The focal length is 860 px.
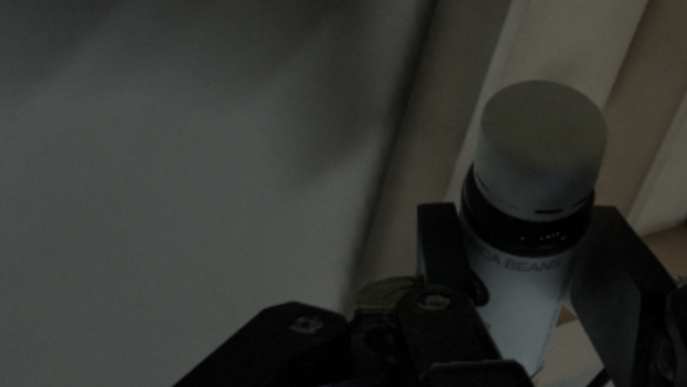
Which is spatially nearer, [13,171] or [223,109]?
[13,171]

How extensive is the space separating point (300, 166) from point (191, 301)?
4.6 centimetres

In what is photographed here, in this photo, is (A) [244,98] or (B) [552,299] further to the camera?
(A) [244,98]

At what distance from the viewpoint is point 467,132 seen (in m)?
0.210

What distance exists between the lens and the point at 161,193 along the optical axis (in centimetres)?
20.4

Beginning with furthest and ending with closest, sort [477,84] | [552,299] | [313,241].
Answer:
[313,241] → [477,84] → [552,299]

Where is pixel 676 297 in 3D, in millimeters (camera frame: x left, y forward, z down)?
(-49, 124, 15)

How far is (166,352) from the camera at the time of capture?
0.235m

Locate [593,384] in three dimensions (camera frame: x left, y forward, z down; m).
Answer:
(-0.128, 0.432, 0.098)

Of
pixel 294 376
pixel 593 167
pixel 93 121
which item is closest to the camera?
pixel 294 376

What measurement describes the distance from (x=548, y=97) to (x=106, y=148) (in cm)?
9.8

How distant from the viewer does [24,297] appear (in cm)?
20.0

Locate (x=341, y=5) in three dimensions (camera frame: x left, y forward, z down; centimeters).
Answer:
(0.1, 20.2, -4.4)

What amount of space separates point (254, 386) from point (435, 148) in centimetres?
12.7

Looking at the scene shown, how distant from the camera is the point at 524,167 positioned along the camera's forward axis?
134 millimetres

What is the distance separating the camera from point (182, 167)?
20.3 cm

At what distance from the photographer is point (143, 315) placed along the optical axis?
223 mm

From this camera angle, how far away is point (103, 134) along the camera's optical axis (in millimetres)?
187

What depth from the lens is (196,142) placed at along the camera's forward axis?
0.201 metres

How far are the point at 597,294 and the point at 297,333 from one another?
0.207 ft

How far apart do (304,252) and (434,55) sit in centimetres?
6.8

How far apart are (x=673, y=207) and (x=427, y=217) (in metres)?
0.231

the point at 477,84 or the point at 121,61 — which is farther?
the point at 477,84
